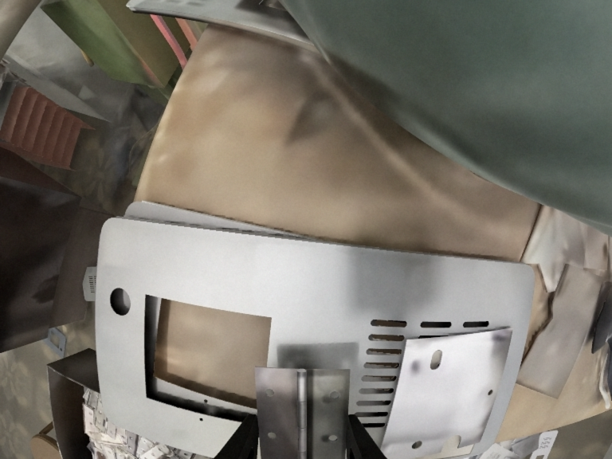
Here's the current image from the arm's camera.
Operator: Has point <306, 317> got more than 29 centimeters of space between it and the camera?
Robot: Nope
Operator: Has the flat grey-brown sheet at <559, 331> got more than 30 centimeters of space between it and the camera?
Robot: Nope
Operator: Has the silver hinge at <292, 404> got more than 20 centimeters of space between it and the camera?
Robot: Nope
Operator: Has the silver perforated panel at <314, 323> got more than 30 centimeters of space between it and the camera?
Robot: Nope
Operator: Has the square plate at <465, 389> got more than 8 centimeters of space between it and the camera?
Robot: Yep
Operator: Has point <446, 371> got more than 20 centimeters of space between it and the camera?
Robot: Nope
